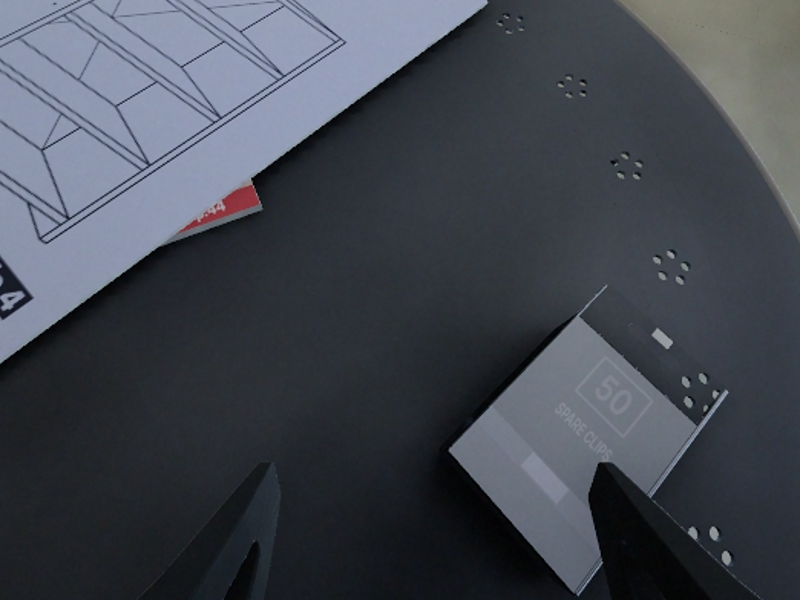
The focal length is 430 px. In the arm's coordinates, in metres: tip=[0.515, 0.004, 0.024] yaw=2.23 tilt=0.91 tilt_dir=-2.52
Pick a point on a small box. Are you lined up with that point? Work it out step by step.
Small box: pixel (583, 381)
Spot straight below the gripper: (417, 467)
Offset right in the image ≈ 0.055 m
Offset up in the image ≈ 0.027 m
Image right, in the arm's axes = (cos(yaw), sin(yaw)) = (cos(2.23), sin(2.23)) = (-0.612, 0.790)
Image up, in the arm's axes = (-sin(yaw), cos(yaw)) = (-0.790, -0.612)
Move = offset right * image right + offset up * image up = 0.055 * (-0.612, 0.790) + 0.027 * (-0.790, -0.612) = (-0.055, 0.027) m
Goal = tip + move = (0.515, 0.004) + (-0.055, 0.027) = (0.460, 0.031) m
Length of the move = sqrt((-0.055)^2 + 0.027^2) = 0.061 m
Lined up (within 0.02 m)? 0.061 >= 0.02, so no
